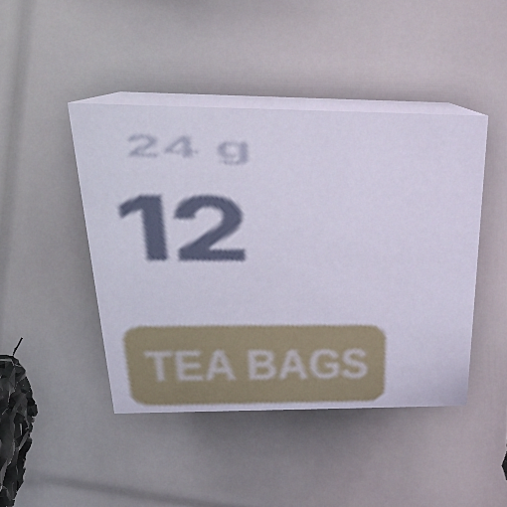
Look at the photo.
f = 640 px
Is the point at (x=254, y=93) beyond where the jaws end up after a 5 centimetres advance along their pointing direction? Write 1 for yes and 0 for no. 0
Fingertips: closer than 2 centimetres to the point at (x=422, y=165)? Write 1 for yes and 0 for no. 0
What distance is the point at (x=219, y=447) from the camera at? 12.6 centimetres.
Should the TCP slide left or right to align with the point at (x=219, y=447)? Left.
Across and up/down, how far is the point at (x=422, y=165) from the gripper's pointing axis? Right: 2.2 centimetres, up: 3.4 centimetres.
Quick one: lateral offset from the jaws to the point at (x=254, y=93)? Left: 0.2 centimetres.
